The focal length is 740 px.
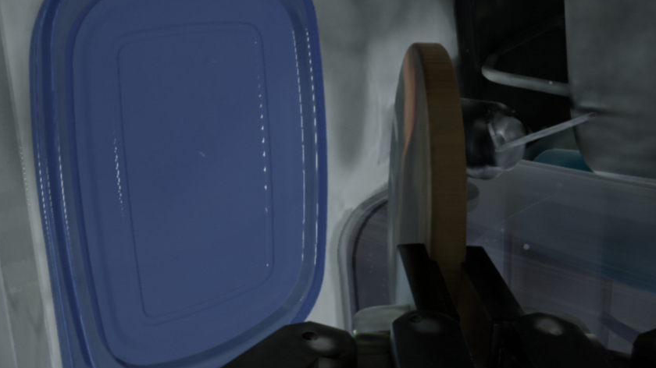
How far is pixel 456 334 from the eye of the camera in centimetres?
12.1

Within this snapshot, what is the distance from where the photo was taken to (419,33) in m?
0.340

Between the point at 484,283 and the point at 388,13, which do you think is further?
the point at 388,13

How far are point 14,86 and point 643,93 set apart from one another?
0.742 feet

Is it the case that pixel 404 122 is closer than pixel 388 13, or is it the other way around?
pixel 404 122

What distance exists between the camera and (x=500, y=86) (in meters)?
0.382

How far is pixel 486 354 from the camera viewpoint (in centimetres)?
13.5

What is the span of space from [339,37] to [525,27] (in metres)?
0.131

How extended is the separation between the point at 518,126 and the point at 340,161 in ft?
0.248

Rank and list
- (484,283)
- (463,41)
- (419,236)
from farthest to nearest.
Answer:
(463,41), (419,236), (484,283)

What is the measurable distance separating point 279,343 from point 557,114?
33.4 cm

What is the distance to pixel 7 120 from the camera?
0.224 meters

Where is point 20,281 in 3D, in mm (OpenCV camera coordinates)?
(-103, 33, 248)

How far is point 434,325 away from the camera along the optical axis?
124 millimetres

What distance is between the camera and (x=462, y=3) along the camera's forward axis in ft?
1.130

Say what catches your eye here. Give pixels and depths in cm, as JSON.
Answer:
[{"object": "wooden coaster", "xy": [434, 95], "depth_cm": 16.5}]

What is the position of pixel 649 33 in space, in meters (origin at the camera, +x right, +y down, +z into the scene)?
(0.120, -0.056, 0.276)

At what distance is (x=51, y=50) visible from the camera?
8.42 inches
